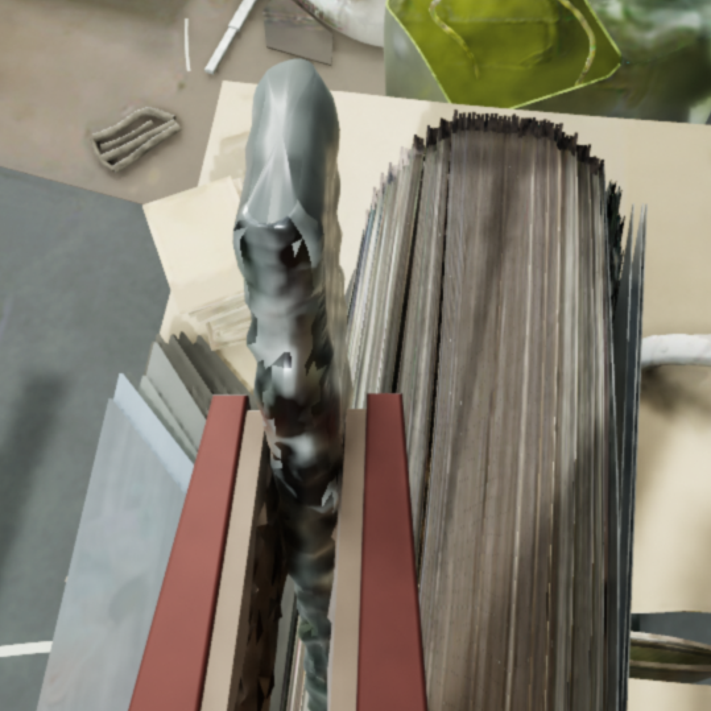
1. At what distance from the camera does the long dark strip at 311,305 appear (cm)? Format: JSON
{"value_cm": 7.5}
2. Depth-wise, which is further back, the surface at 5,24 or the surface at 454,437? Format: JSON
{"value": "surface at 5,24"}
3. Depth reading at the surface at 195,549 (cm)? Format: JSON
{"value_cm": 8.3}
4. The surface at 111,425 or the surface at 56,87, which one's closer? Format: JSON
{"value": "surface at 111,425"}
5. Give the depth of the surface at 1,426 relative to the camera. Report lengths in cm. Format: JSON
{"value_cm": 106.0}
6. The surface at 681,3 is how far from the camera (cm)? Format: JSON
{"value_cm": 79.6}
